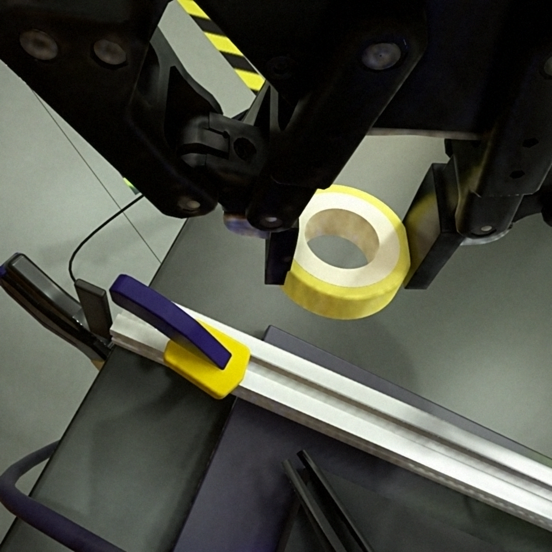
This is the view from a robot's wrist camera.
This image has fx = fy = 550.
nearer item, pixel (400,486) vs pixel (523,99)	pixel (523,99)
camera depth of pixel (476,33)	7.8cm
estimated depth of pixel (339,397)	28.0cm
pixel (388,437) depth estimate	27.1cm
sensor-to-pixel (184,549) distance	26.1cm
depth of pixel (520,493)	27.4cm
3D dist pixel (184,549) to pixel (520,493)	16.6cm
